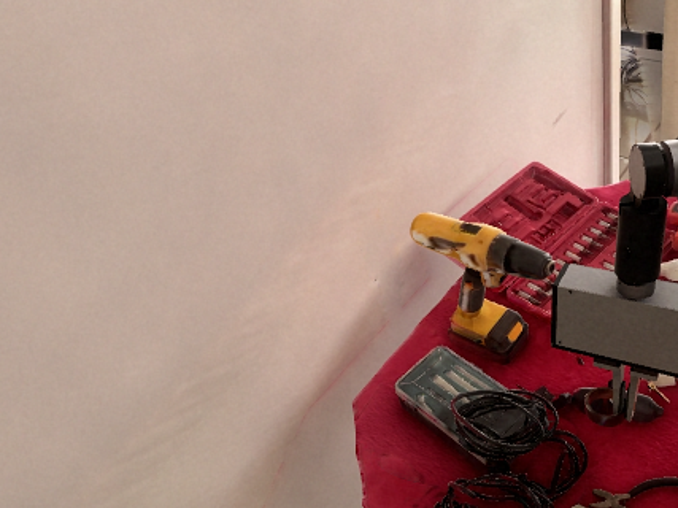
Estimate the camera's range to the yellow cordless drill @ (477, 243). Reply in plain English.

Maybe 0.932 metres.

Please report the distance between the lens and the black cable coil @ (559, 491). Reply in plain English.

I'd estimate 0.882 metres.

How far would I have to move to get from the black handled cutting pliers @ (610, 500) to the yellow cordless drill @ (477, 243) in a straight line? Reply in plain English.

Around 0.320 metres, point to point.

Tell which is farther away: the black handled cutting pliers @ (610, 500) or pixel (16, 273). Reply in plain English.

The black handled cutting pliers @ (610, 500), I'd say.

